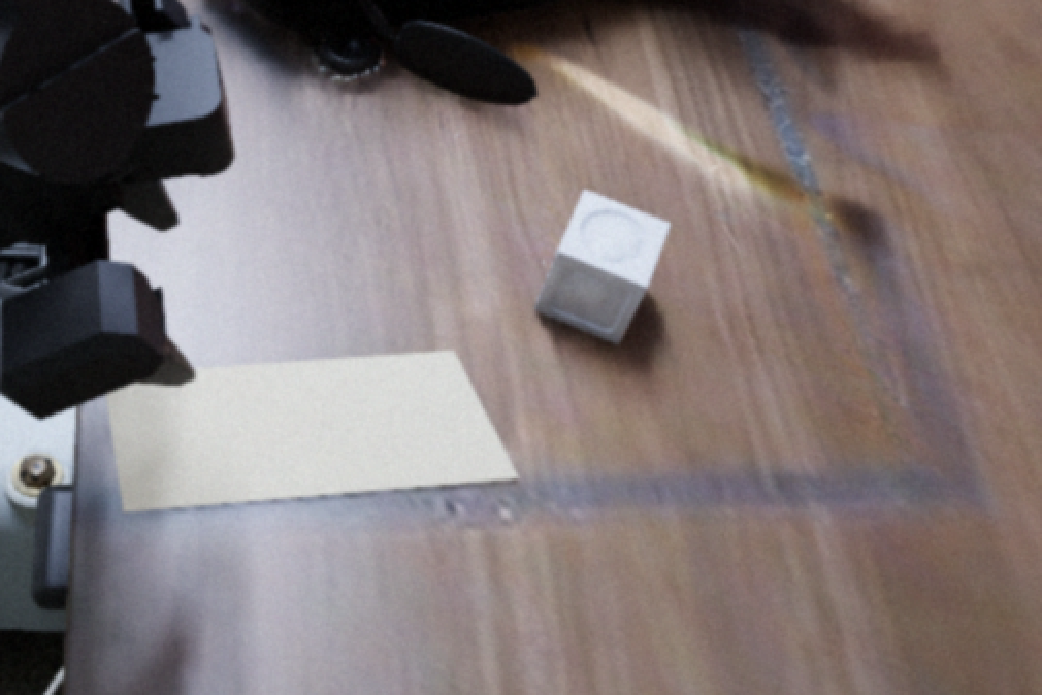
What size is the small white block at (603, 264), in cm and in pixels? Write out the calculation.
Physical span ≈ 7.3 cm
Edges: (578, 327), (628, 206)
Apparent span = sqrt((628 - 578)^2 + (327 - 206)^2) = 131 px
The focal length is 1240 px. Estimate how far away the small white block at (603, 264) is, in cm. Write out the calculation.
Depth = focal length * physical span / apparent span = 1240 * 7.3 / 131 = 69.1 cm
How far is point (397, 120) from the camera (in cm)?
78.3
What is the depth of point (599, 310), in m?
0.702
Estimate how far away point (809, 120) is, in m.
0.849
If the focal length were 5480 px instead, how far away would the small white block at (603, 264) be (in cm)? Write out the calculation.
Depth = focal length * physical span / apparent span = 5480 * 7.3 / 131 = 305.4 cm
